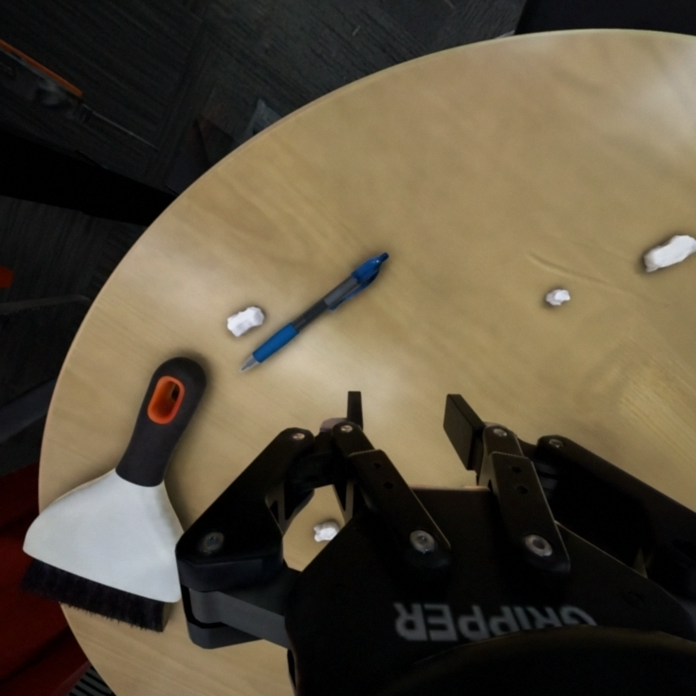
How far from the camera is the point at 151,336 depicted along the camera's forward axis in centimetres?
23.9

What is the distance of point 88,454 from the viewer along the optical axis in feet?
0.87

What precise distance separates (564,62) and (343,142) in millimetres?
147

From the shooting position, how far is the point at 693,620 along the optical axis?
0.06 m

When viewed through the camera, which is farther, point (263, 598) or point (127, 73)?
point (127, 73)

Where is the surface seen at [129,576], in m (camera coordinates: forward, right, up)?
(0.266, -0.192, -0.201)

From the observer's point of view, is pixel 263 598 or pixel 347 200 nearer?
pixel 263 598

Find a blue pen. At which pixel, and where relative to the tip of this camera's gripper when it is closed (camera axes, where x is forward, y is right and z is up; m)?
(343, 290), offset (0.050, -0.033, 0.074)

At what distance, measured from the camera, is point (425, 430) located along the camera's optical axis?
26.2cm

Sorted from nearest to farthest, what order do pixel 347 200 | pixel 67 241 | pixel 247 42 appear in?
pixel 347 200 → pixel 247 42 → pixel 67 241

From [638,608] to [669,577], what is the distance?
0.062ft

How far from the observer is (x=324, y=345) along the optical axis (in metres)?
0.24

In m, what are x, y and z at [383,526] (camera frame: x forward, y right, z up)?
(0.073, 0.009, -0.043)

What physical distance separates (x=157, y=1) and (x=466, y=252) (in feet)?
3.64

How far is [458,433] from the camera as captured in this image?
14.5 centimetres

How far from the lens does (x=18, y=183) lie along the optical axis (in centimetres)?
34.2

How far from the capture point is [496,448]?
109 millimetres

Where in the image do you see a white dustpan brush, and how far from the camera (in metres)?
[134,534], 0.249 metres

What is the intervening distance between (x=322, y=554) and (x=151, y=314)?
9.09 inches
